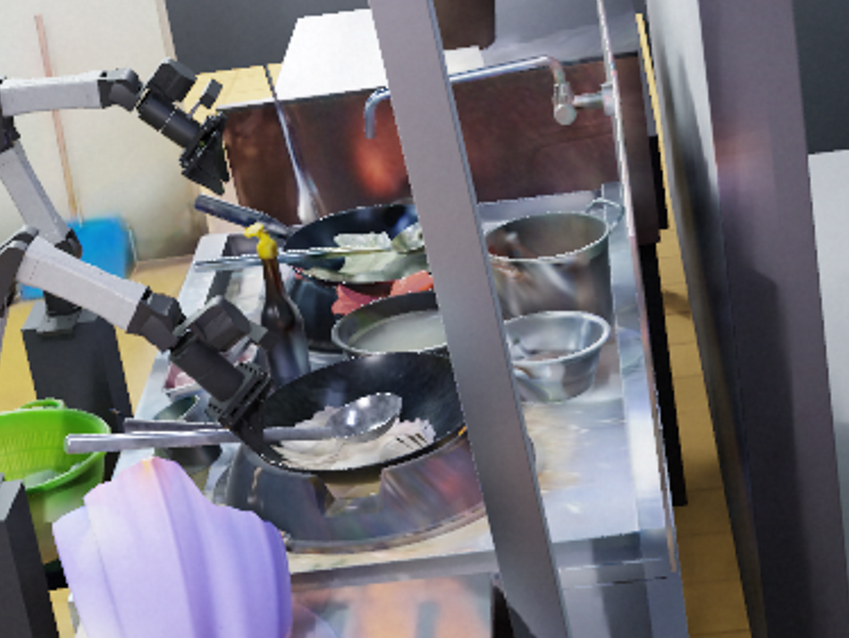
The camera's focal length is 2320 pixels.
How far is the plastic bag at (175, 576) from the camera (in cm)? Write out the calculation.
Physical size ~ 26.9 cm
Edges: (75, 605), (283, 545)
Size in the image = sqrt((283 - 75)**2 + (605 - 545)**2) = 216 px
Depth = focal length * physical size / size in the image = 2320 * 26.9 / 216 = 288.9 cm
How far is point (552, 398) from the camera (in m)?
3.74
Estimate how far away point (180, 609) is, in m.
2.77
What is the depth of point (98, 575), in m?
2.80
